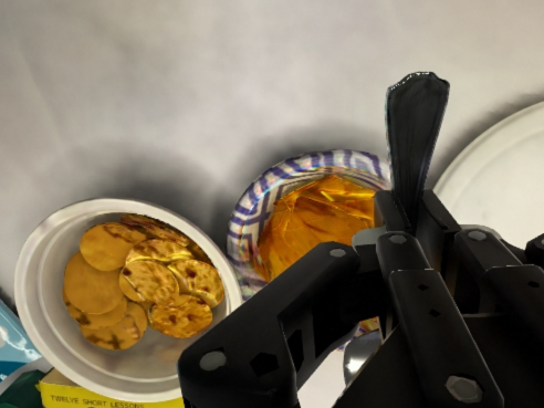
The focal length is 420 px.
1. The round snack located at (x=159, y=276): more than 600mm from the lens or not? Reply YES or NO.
NO
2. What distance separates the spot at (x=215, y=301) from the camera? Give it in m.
0.317m.
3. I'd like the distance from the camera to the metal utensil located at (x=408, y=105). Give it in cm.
It's 13.2cm away.
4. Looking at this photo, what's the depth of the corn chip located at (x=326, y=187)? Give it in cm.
I'd say 29.0cm.
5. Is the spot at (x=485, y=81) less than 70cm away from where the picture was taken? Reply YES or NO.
YES
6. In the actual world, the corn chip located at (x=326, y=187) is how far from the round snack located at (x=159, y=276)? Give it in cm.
My estimate is 13.4cm.
